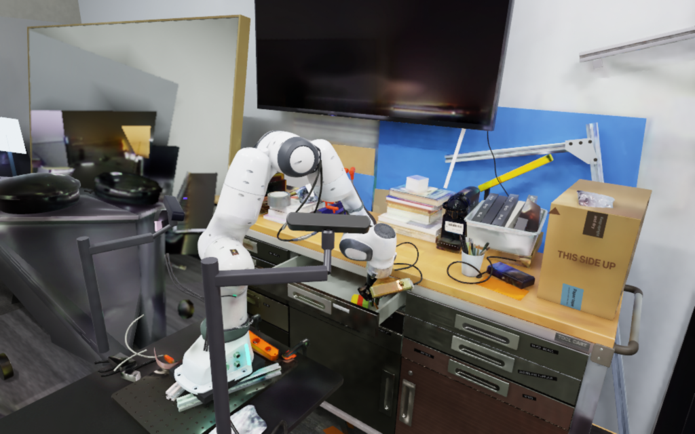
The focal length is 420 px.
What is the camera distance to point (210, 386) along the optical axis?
111.6 centimetres

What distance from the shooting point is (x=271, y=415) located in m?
1.105

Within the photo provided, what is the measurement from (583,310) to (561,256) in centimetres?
17.5

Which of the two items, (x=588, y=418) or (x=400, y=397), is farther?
(x=400, y=397)

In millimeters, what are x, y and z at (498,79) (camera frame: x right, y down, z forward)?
(627, -573, 1737)

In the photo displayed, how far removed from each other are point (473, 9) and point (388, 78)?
0.475 m

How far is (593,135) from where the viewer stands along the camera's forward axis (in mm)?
1697

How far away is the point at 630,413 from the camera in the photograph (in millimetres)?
1949

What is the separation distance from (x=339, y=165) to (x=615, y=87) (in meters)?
1.261

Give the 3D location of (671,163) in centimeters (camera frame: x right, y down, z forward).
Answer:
(126.5, -20.8, 163.3)

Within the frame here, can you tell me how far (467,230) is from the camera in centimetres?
158.7

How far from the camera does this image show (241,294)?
3.681 feet

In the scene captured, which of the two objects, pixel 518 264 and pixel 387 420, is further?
pixel 387 420

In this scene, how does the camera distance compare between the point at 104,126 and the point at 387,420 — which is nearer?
the point at 387,420

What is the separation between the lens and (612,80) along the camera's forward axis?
1.677 meters

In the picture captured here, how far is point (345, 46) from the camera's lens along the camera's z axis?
211.7 centimetres

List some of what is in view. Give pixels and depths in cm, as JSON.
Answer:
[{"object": "drawer", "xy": [436, 358], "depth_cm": 147.9}, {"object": "cardboard box", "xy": [579, 236], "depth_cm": 121.2}, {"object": "book", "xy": [395, 201], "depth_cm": 183.4}, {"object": "orange paper", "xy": [510, 289], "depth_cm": 137.5}]

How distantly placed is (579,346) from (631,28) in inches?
48.87
